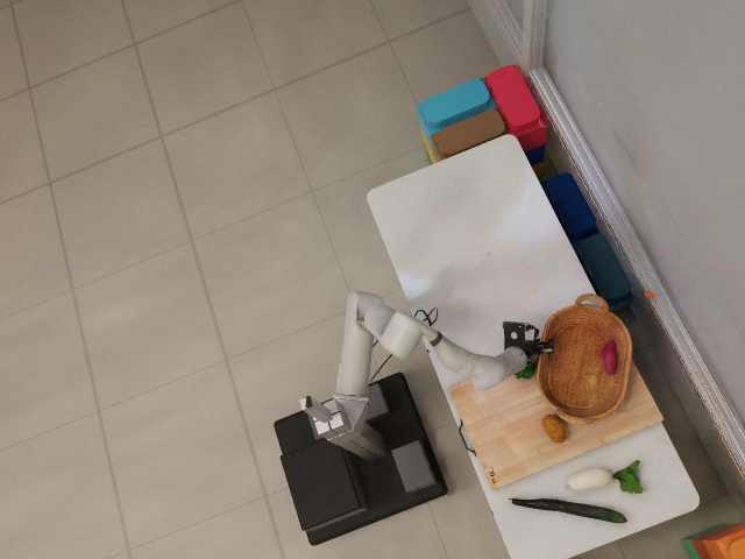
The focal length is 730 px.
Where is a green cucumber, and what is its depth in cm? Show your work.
Position in the image: (593, 510)
Edges: (515, 498), (626, 517)
Size in the image = sqrt((626 - 515)^2 + (517 - 498)^2) = 113 px
Real size ≈ 32.4 cm
Distance = focal length * real size / size in the image = 730 * 32.4 / 113 = 209.3 cm
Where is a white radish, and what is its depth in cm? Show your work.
Position in the image: (584, 480)
Edges: (569, 476), (636, 476)
Size in the image = 636 - 569 = 67 px
Real size ≈ 19.8 cm
Distance = focal length * real size / size in the image = 730 * 19.8 / 67 = 215.7 cm
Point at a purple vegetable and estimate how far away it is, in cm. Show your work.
Position in the image: (612, 366)
Edges: (608, 342), (612, 374)
Size in the image = sqrt((612 - 608)^2 + (374 - 342)^2) = 32 px
Real size ≈ 10.3 cm
Distance = focal length * real size / size in the image = 730 * 10.3 / 32 = 235.0 cm
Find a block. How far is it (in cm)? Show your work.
Position in the image: (506, 96)
Edges: (498, 68), (537, 146)
Size in the image = sqrt((537 - 498)^2 + (146 - 68)^2) = 87 px
Real size ≈ 33.9 cm
Distance = focal length * real size / size in the image = 730 * 33.9 / 87 = 284.4 cm
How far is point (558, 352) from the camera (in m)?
2.35
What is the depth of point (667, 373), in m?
2.81
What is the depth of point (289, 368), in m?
3.10
